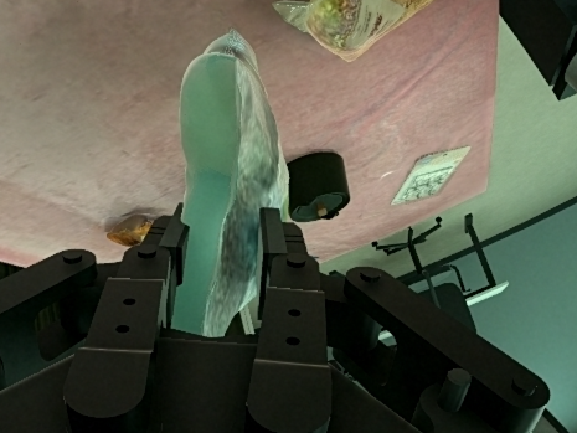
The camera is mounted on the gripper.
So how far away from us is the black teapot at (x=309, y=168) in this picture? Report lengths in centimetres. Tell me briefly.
55.9 centimeters, roughly.
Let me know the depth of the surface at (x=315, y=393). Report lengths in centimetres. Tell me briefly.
Roughly 6.5 centimeters from the viewpoint.
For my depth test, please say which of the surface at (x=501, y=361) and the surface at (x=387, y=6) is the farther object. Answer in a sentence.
It's the surface at (x=387, y=6).
